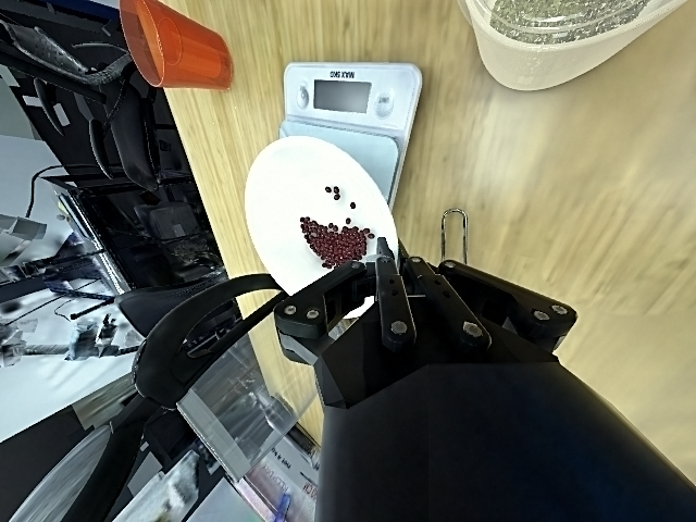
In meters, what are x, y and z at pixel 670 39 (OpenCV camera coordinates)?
(0.173, -0.119, 0.112)

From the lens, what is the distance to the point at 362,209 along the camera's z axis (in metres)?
0.189

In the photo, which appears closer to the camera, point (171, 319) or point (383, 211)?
point (383, 211)

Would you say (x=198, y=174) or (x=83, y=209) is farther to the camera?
(x=83, y=209)

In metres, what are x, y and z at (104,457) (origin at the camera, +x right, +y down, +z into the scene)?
(-0.183, 0.148, 0.157)

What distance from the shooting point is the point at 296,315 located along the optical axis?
85mm

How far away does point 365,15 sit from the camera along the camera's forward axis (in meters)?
0.176

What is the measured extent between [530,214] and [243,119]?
363 millimetres

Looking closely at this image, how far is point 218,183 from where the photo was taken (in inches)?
15.61

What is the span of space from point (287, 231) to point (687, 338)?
340mm

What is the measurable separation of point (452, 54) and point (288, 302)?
0.215 meters

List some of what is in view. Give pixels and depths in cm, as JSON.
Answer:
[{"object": "translucent container", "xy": [542, 73], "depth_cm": 10.3}, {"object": "large red cup", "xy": [186, 38], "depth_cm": 22.1}, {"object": "red beans", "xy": [357, 241], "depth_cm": 20.2}, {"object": "white bowl", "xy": [288, 190], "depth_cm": 20.7}, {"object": "box", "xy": [309, 455], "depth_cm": 72.2}]

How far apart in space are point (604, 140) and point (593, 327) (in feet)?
0.495

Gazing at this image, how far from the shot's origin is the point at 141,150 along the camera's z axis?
1.012m

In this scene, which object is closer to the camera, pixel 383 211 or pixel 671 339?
pixel 383 211

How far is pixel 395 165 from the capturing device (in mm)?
187

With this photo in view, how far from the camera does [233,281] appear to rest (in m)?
0.262

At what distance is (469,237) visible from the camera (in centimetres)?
20.4
